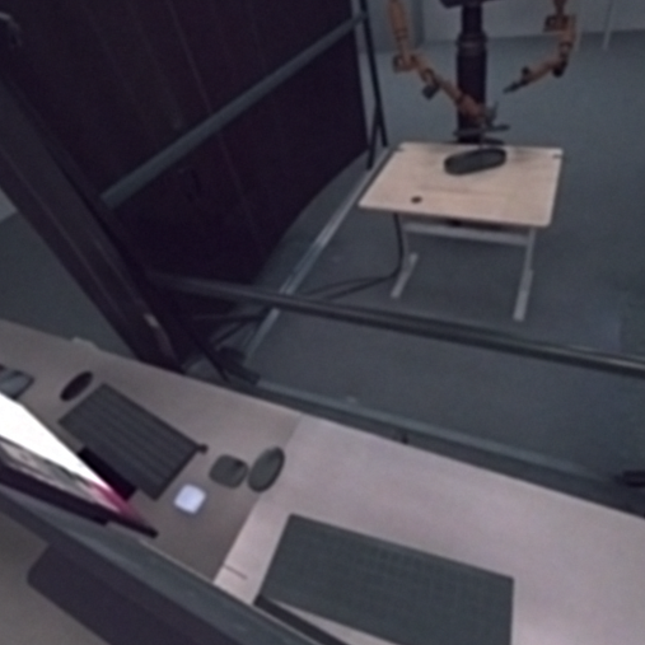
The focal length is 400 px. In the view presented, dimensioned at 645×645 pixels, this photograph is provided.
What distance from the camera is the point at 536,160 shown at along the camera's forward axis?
5.280 ft

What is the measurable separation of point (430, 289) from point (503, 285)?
0.397 metres

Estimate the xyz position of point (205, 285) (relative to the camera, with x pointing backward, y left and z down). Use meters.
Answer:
(-1.451, 0.394, -0.133)

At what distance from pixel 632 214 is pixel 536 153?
1.019m

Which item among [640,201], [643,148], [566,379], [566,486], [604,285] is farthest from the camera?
[643,148]

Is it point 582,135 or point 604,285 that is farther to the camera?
point 582,135

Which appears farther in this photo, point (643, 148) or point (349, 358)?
point (643, 148)

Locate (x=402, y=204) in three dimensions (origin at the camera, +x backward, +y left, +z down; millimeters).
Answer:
(-1639, -345, -510)

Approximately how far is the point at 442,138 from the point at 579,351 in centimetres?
293.9

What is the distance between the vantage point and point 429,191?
1.653 m

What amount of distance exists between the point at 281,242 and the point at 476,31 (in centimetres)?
170.9

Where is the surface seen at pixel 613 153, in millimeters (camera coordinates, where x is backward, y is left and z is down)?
(-2527, -2145, -1244)

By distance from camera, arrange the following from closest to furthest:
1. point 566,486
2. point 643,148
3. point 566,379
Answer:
point 566,486, point 566,379, point 643,148

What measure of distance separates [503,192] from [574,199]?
48.62 inches

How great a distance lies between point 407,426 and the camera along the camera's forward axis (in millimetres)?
1655

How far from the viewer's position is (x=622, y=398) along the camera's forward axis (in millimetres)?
1492

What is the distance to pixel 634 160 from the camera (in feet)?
7.926

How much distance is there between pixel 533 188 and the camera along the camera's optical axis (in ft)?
4.880

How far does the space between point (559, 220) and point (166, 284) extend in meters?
2.198

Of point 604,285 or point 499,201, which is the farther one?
point 604,285

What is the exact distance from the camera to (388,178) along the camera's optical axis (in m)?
1.799

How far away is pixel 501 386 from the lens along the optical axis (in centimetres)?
168.1

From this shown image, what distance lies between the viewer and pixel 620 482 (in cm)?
129.5
